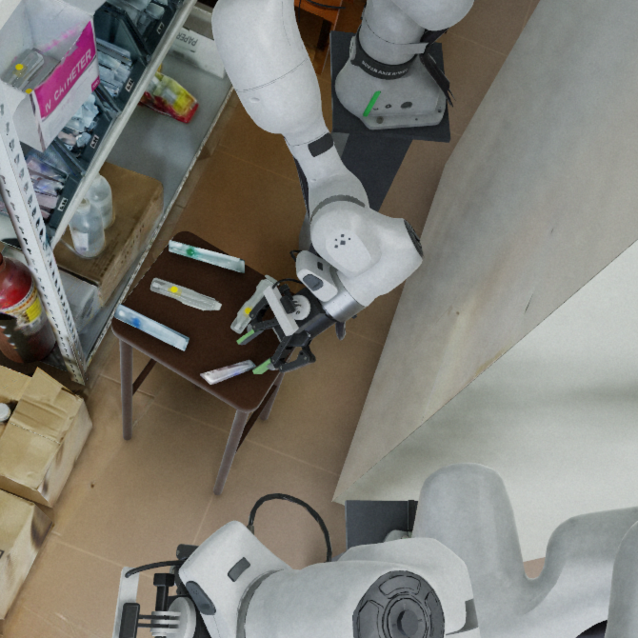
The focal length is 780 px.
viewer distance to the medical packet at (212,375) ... 1.29 m
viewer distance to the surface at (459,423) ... 1.25 m
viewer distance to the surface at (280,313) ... 1.18 m
